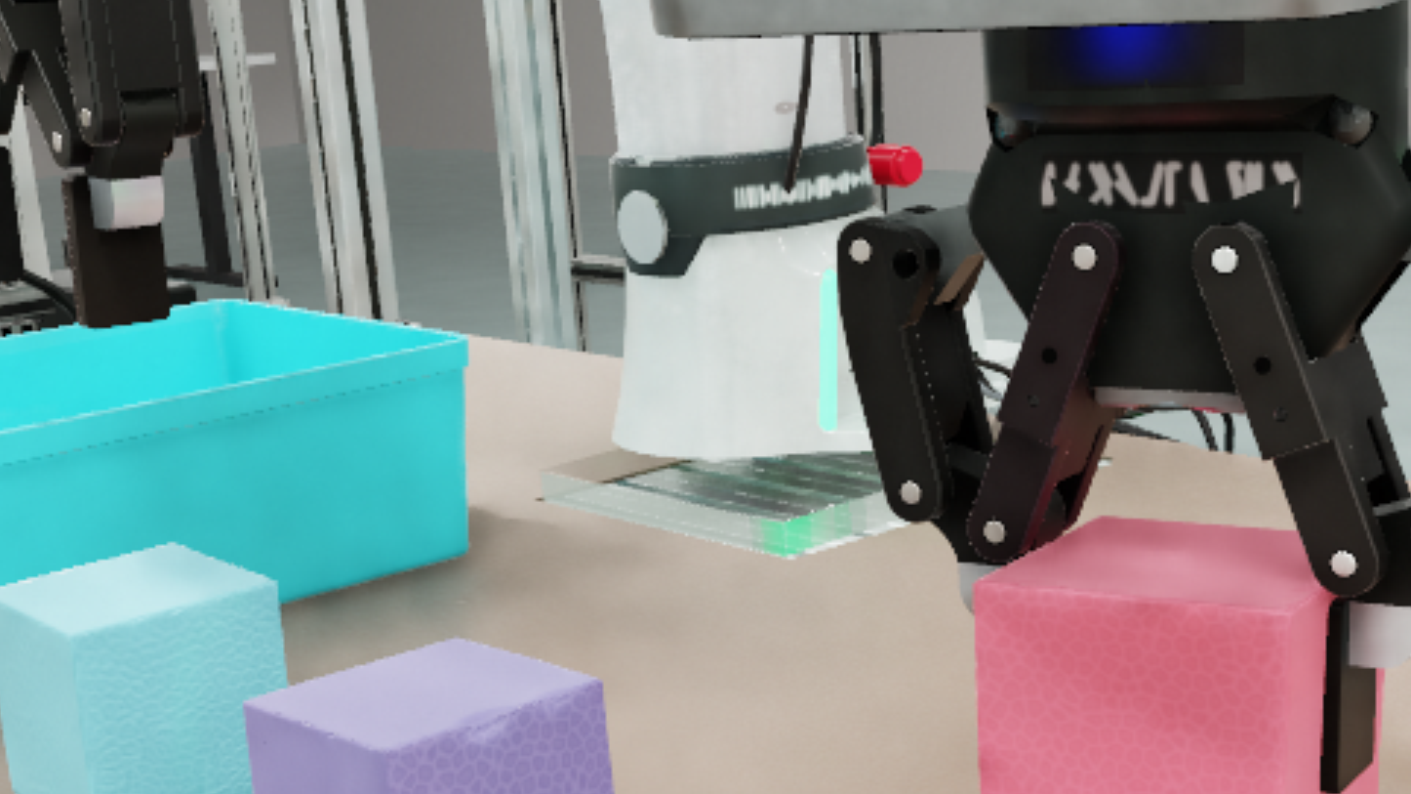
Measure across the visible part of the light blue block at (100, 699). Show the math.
Actual size ≈ 8.2 cm
Endpoints: (0, 716), (286, 668)
Apparent size = sqrt((286 - 0)^2 + (716 - 668)^2) = 290 px
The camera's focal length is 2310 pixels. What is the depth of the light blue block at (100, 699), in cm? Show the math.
Distance = focal length * actual size / apparent size = 2310 * 8.2 / 290 = 65.3 cm
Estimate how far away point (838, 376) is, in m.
1.101
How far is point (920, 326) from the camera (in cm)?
45.3
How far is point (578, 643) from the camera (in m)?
0.946
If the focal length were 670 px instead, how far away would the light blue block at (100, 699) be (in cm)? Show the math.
Distance = focal length * actual size / apparent size = 670 * 8.2 / 290 = 18.9 cm
